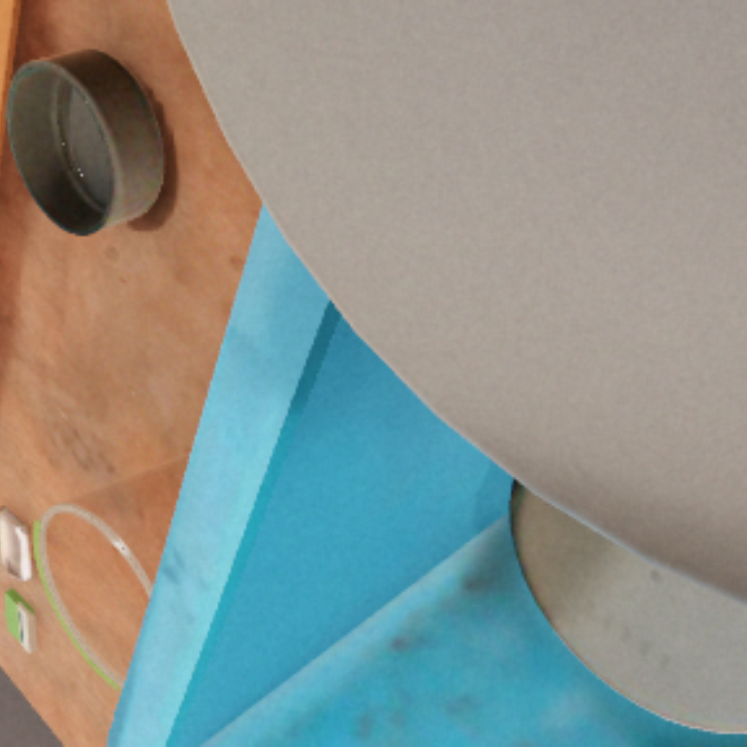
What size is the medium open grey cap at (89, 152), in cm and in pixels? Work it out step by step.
True span ≈ 9.0 cm
Edges: (57, 54), (113, 225)
Apparent span = √((113 − 57)² + (225 − 54)²) = 180 px
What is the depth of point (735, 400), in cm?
7.2
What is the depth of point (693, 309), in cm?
7.1
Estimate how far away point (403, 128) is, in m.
0.082
